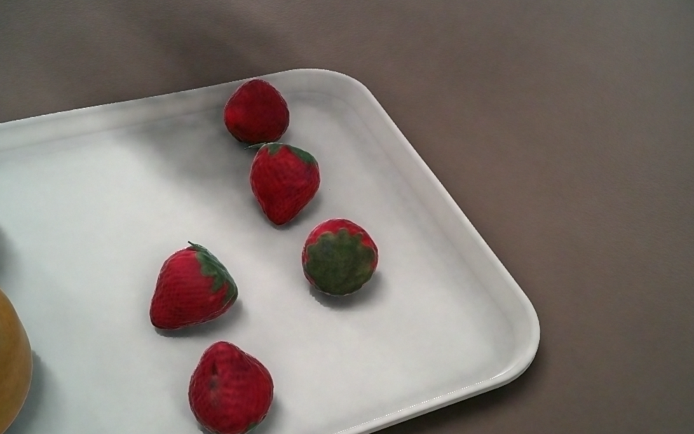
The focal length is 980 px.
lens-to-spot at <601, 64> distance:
0.57 metres
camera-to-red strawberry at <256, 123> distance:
0.47 metres
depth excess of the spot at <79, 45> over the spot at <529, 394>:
0.16 metres
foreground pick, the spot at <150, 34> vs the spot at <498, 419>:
the spot at <498, 419>
